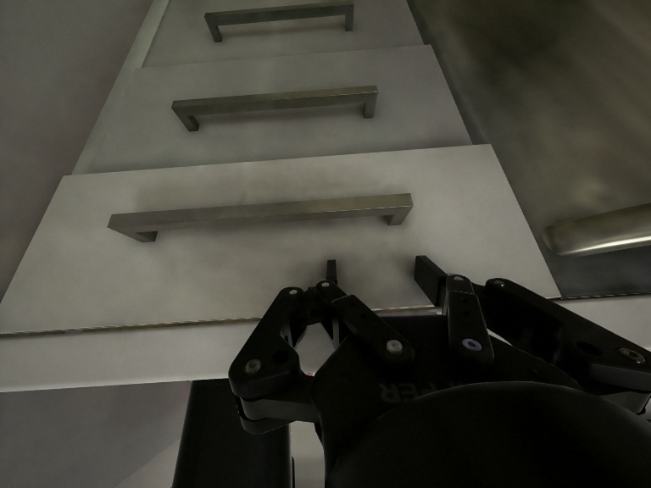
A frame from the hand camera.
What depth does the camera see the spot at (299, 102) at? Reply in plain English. From the viewpoint of this photo, the spot at (299, 102) is 23.8 centimeters away.
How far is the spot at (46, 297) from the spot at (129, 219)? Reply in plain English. The straight-line distance between the spot at (46, 297) and the spot at (129, 219) is 10.5 centimeters.
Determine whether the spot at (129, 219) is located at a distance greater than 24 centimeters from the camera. No.
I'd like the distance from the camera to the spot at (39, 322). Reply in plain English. Measured from the camera, the spot at (39, 322) is 16.7 centimeters away.
